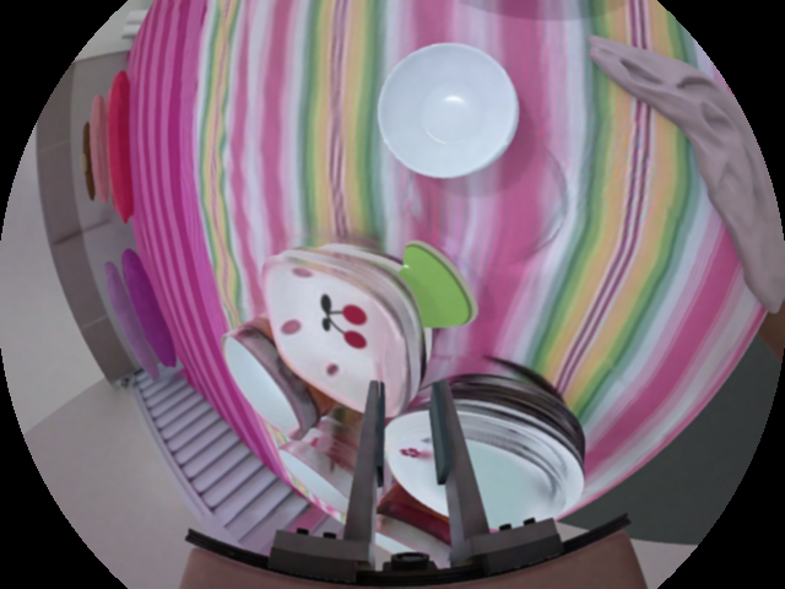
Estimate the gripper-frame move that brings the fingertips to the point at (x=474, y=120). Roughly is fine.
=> Right 4 centimeters; up 13 centimeters; forward 7 centimeters.
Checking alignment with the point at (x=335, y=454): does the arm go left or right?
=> Left.
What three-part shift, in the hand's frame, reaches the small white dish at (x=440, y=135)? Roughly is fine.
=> Right 2 centimeters; up 12 centimeters; forward 8 centimeters.
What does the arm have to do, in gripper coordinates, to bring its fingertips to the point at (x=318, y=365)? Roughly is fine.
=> Left 7 centimeters; down 4 centimeters; forward 7 centimeters.
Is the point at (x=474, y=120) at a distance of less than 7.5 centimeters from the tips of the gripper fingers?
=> No.
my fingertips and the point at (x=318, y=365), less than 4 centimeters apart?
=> No.
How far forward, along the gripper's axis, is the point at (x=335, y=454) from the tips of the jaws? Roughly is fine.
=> 5 centimeters.
